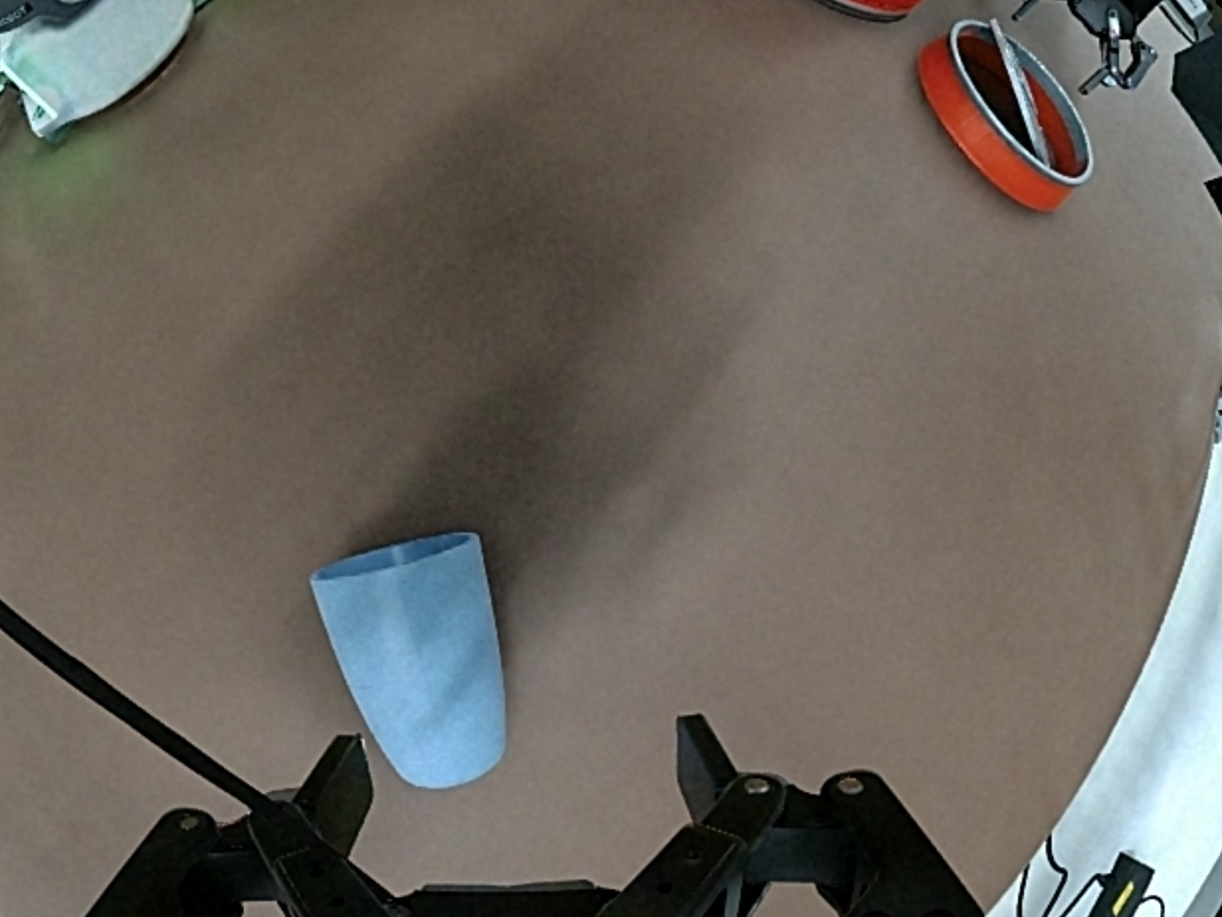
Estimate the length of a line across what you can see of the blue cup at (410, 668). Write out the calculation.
Real size ≈ 6.8 cm
Edges: (348, 684), (498, 646)
Size in pixels = sqrt((498 - 348)^2 + (684 - 646)^2) = 155 px
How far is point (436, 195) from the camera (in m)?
0.294
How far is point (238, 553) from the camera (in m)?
0.291
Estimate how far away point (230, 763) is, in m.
0.292
